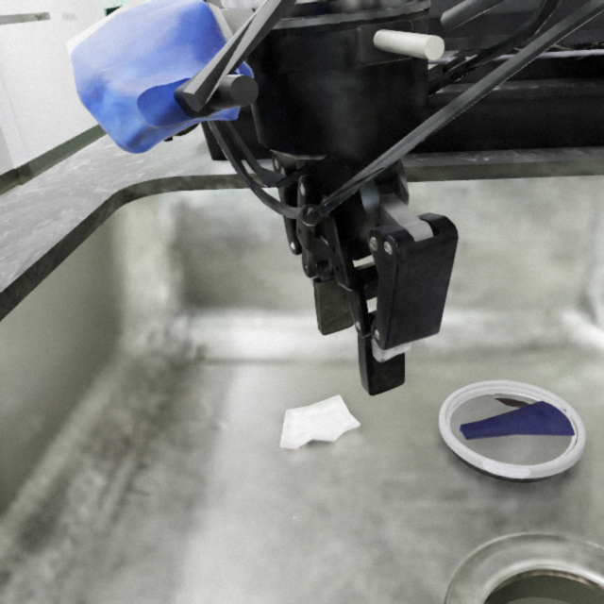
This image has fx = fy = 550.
> Tell which is farther away: pixel (x=492, y=571) or the cup lid located at (x=543, y=449). Tell me briefly.
It's the cup lid located at (x=543, y=449).
> Going by depth from the camera, is pixel (x=250, y=492) the nearer one relative to pixel (x=265, y=164)? Write 1 for yes and 0 for no.
1
> Pixel (x=182, y=236) further away than the white paper scrap located at (x=310, y=421)? Write 1 for yes and 0 for no.
1
